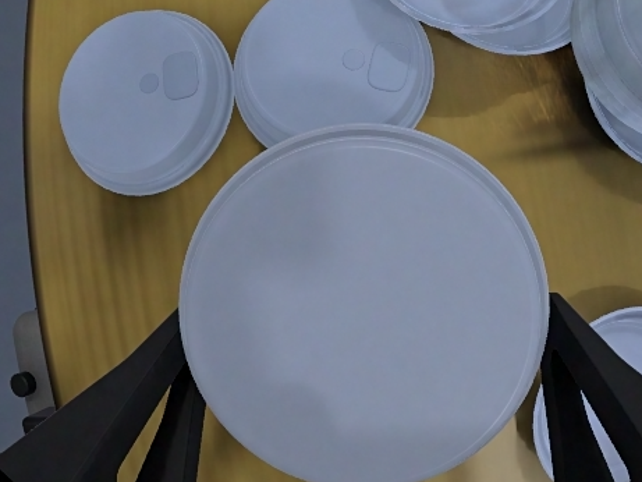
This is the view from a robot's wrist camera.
- fingertip plane to pixel (159, 20): 11.5 centimetres
- TCP to pixel (113, 113) along tool axis: 8.7 centimetres
- pixel (159, 20) side-to-side offset from the gripper axis: left by 9.1 centimetres
- lateral correction for pixel (113, 113): left
